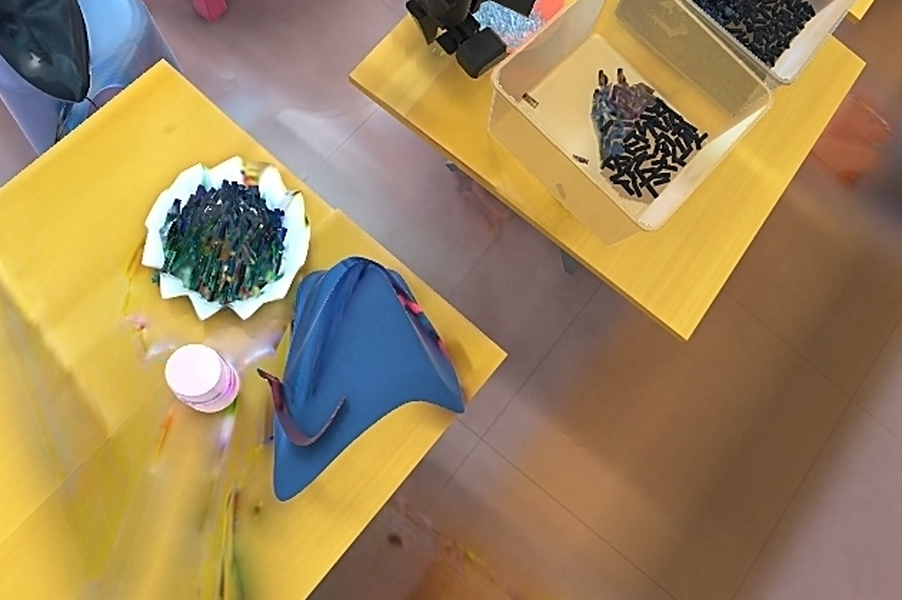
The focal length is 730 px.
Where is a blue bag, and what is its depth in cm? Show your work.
Position in the image: (389, 366)
Opposite edges: (273, 399), (429, 321)
Size in the image = √((429 - 273)² + (399 - 321)²) = 174 px
Real size ≈ 21.1 cm
Distance = focal length × real size / size in the image = 730 × 21.1 / 174 = 88.5 cm
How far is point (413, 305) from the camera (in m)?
0.903
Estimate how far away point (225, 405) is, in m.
0.856
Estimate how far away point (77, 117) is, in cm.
120.4
